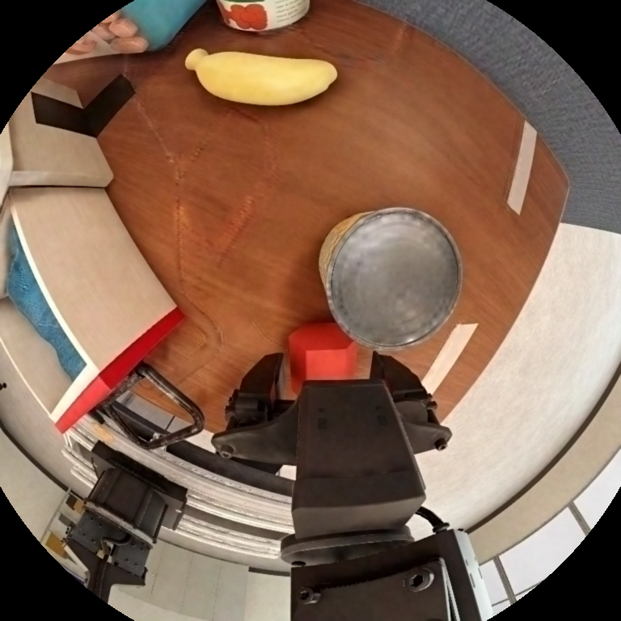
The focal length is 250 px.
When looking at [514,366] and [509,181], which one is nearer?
[509,181]

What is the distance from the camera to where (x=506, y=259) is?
0.150 m

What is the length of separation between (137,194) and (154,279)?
62 millimetres

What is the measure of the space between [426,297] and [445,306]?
0.039 feet

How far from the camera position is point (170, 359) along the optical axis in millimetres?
170

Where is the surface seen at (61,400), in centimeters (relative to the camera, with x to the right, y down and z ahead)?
(-14.8, 5.4, 8.5)

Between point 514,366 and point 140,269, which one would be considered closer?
point 140,269

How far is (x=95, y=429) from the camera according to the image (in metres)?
0.189

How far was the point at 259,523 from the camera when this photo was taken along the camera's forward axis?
0.261 m

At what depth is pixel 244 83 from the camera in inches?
3.43

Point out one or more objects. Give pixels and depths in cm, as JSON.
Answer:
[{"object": "drawer", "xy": [90, 257], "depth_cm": 9.5}, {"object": "yellow toy banana", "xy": [221, 81], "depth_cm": 8.6}]

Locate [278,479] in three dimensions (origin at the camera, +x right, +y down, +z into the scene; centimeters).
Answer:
(-4.3, 22.7, 27.3)

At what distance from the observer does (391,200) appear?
0.448ft

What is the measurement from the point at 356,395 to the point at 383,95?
17.3 centimetres

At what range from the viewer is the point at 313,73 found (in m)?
0.088

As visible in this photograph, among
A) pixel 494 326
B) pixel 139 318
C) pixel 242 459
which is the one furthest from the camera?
pixel 242 459

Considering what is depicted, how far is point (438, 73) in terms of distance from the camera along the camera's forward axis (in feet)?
0.329

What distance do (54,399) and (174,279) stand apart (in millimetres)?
137
